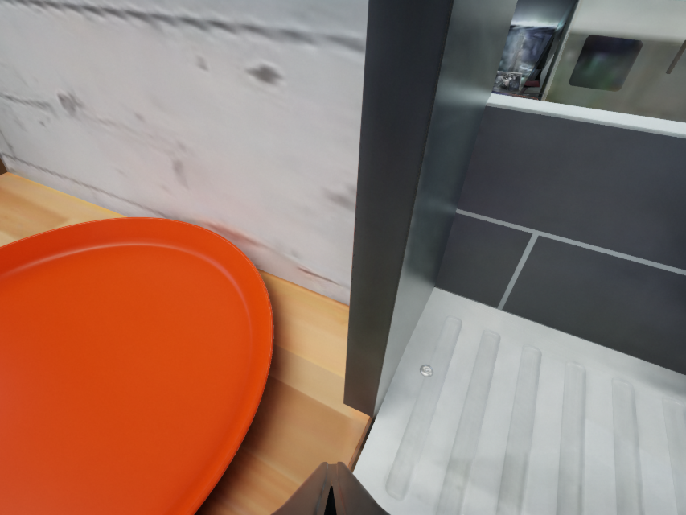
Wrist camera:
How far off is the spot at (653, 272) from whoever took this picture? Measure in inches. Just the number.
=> 5
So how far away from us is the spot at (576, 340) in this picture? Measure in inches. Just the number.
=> 7
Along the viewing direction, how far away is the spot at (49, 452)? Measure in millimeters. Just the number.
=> 126
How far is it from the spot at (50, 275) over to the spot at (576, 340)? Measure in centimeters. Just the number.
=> 28
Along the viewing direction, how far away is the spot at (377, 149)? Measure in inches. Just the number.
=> 3
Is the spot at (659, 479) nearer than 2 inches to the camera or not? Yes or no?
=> No.
